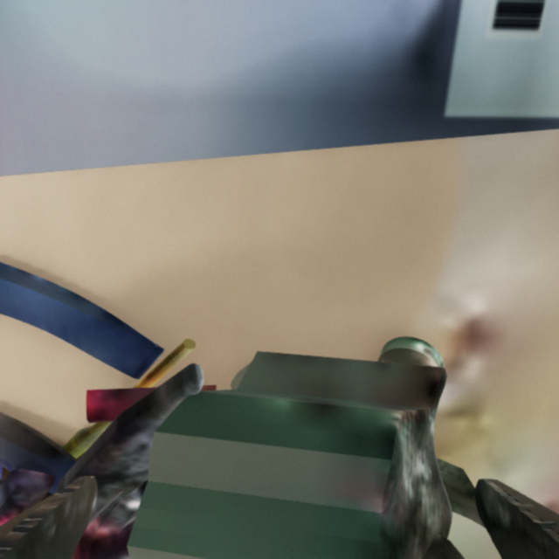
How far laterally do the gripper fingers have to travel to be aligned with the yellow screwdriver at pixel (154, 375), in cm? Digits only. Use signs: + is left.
4.0

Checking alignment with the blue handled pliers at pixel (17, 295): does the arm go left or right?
left

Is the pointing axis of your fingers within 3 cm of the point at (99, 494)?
no

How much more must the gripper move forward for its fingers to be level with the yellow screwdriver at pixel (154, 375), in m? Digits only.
0.047

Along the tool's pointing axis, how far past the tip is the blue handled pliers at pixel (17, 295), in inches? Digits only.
1.2

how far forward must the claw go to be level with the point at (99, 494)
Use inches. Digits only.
1.1

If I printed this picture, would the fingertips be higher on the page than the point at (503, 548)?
yes

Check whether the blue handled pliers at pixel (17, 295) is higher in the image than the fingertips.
yes

